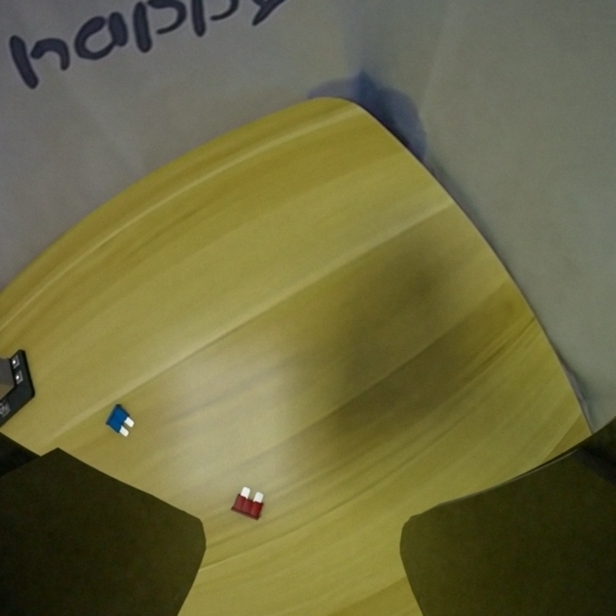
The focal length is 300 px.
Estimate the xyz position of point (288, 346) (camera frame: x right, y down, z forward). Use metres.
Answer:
(-0.013, 0.026, 0.203)

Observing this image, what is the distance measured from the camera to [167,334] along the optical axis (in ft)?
0.673

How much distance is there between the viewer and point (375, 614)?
140 millimetres

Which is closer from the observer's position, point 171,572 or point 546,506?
point 546,506

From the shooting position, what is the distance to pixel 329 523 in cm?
16.7

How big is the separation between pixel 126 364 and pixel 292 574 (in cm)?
19.6

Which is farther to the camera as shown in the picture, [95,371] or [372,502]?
[95,371]

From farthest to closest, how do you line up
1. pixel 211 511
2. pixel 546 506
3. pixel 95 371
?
pixel 95 371 > pixel 211 511 > pixel 546 506

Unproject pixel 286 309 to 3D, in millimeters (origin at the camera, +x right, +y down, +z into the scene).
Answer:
(-15, 1, 211)

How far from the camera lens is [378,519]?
0.167m

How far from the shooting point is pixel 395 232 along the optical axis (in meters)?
0.229

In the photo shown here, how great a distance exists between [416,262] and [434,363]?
78 millimetres

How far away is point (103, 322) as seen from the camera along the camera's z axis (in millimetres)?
207

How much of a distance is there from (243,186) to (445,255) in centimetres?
18.0

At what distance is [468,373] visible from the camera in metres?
0.196

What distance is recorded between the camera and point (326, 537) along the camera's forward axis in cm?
16.3

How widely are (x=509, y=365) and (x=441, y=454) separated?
0.087 meters
